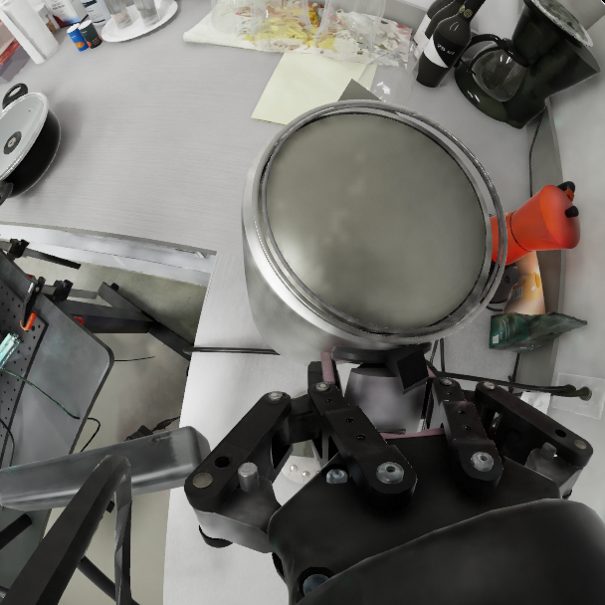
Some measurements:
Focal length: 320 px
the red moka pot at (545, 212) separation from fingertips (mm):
411
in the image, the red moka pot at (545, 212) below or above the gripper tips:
above
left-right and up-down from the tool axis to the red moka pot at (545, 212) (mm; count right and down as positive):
316, -128
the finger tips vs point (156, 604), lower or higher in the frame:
higher
